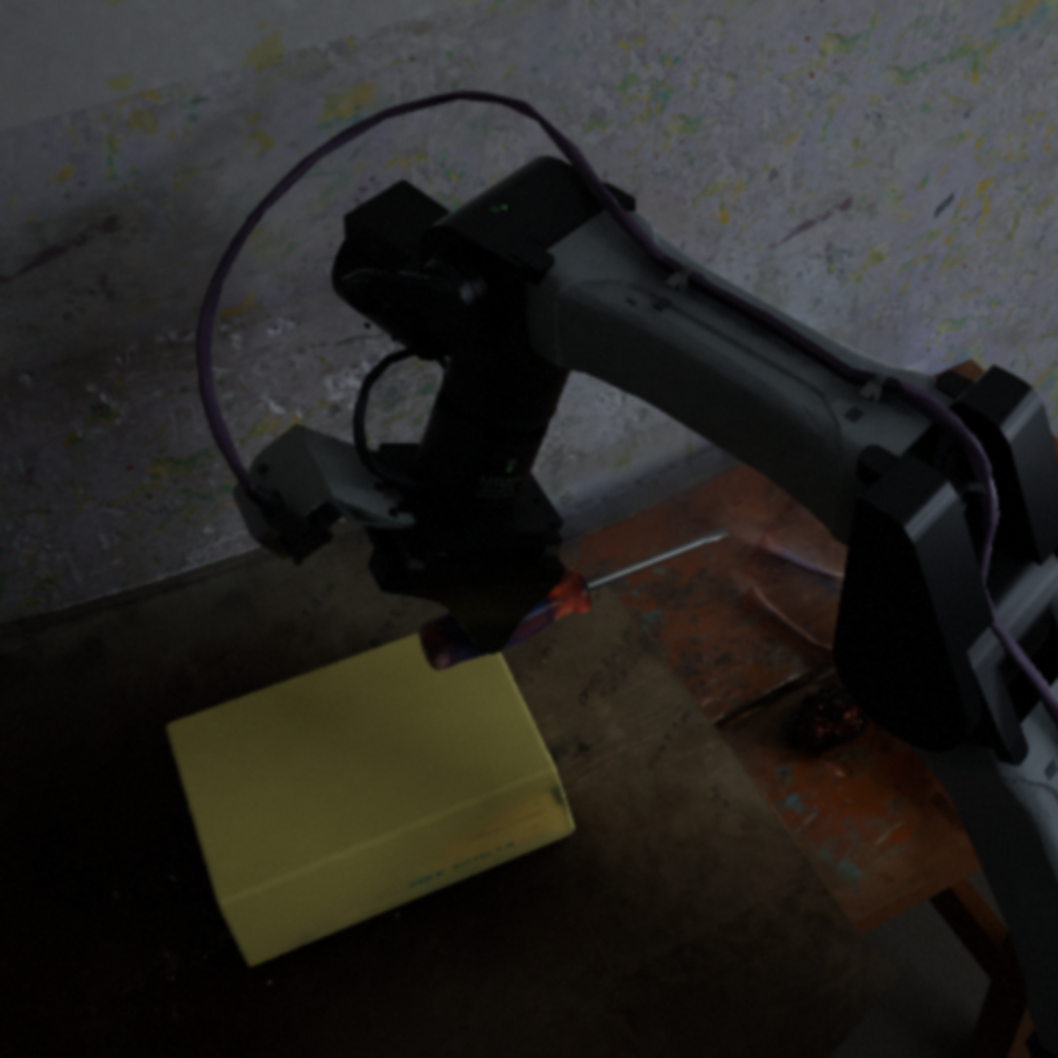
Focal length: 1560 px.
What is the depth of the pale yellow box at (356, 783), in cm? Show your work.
Physical size ≈ 19.4 cm
Opposite edges: (200, 848), (529, 713)
Apparent size = sqrt((529 - 200)^2 + (848 - 713)^2) = 356 px
Distance from the camera = focal length * physical size / apparent size = 1560 * 19.4 / 356 = 85.0 cm
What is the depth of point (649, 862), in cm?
92.6
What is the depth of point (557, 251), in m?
0.655
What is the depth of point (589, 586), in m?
0.884
